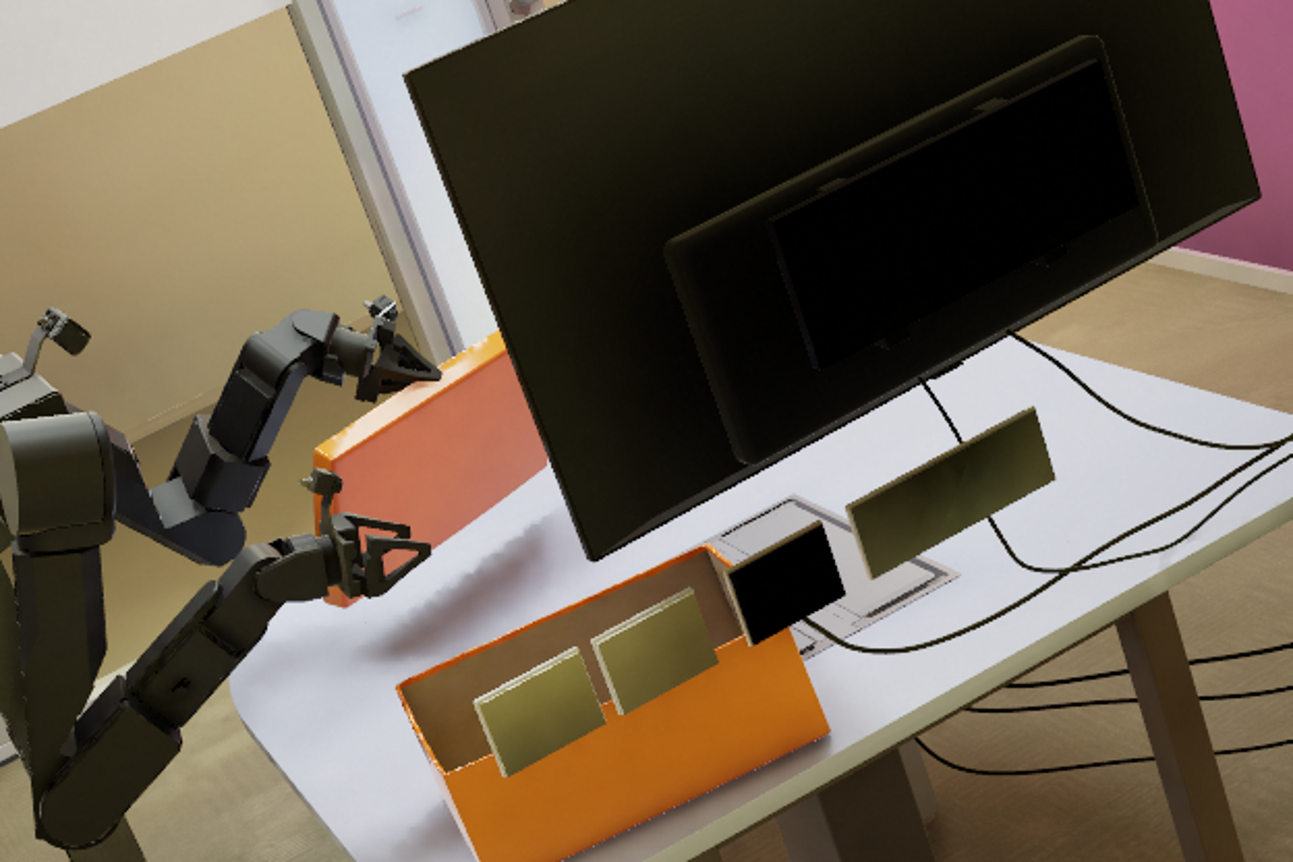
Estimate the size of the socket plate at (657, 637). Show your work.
Actual size ≈ 11.3 cm
Opposite edges: (605, 678), (704, 625)
Size in the image = √((704 − 605)² + (678 − 625)²) = 112 px
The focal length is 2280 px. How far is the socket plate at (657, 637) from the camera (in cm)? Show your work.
Distance = focal length × actual size / size in the image = 2280 × 11.3 / 112 = 230.0 cm
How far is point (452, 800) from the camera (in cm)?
231.8
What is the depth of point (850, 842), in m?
2.766
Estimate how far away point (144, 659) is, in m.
2.494
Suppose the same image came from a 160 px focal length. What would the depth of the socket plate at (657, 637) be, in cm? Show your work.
Distance = focal length × actual size / size in the image = 160 × 11.3 / 112 = 16.1 cm
